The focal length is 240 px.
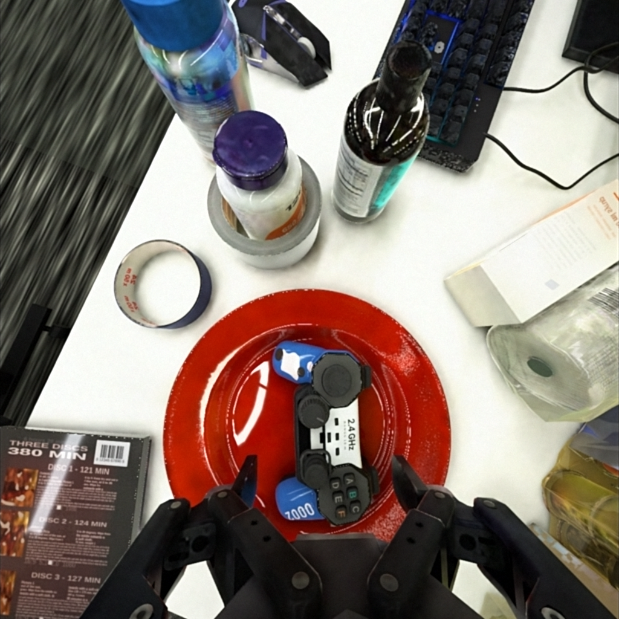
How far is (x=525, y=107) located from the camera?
275 mm

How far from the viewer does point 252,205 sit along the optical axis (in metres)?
0.173

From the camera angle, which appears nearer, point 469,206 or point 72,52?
point 469,206

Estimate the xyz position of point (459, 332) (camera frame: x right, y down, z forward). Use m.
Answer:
(0.155, 0.023, 0.250)

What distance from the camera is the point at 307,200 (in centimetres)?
21.5

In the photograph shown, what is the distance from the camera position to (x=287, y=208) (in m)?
0.188

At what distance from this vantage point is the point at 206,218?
0.861 ft

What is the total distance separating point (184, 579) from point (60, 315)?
1.196 meters

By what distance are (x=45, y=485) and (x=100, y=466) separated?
0.168 feet

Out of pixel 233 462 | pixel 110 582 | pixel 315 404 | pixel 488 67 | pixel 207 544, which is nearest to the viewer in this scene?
pixel 110 582

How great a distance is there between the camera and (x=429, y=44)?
25.8 cm

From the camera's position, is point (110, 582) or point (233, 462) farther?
point (233, 462)

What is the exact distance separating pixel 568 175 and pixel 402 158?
0.815 ft

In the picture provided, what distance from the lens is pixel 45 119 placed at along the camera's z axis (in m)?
1.069

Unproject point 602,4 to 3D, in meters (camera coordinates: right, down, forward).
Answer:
(0.335, -0.348, 0.276)

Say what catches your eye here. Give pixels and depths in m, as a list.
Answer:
- blue tape roll [131, 263]: 0.242 m
- dark bottle [366, 179]: 0.186 m

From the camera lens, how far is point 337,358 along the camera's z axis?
209 mm

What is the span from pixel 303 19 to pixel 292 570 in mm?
433
